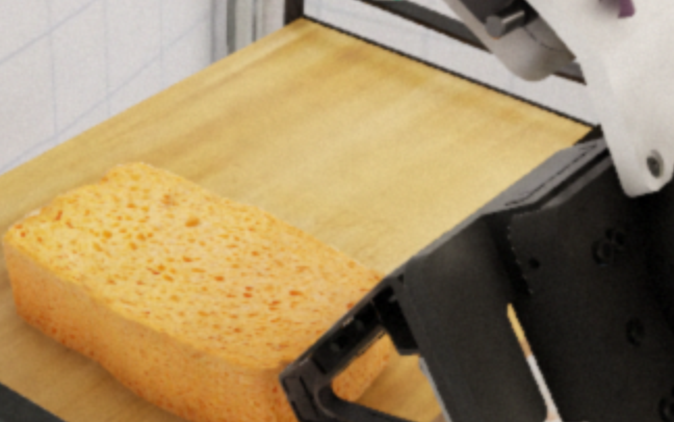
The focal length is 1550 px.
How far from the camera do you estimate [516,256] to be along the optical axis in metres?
0.325

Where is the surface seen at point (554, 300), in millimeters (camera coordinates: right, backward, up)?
(45, -324, -19)

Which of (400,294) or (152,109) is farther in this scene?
(152,109)

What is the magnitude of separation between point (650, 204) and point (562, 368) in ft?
0.135

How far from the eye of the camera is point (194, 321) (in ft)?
1.468

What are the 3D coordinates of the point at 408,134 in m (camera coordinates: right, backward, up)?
(0.028, -0.607, 0.030)

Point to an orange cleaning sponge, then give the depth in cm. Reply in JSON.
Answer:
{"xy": [171, 254], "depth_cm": 47.2}

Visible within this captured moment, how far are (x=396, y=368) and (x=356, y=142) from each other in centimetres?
13.9

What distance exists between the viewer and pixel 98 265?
46.8 centimetres

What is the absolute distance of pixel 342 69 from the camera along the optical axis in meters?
0.650

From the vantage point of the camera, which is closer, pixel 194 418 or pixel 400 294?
pixel 400 294

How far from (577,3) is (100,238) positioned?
0.653ft

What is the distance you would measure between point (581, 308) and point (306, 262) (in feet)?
0.536

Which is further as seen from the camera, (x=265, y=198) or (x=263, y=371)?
(x=265, y=198)

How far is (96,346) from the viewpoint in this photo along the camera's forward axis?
1.557ft

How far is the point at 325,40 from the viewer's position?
671 mm

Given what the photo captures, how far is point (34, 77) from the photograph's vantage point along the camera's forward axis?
1.014m

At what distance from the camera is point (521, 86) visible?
1.192 meters
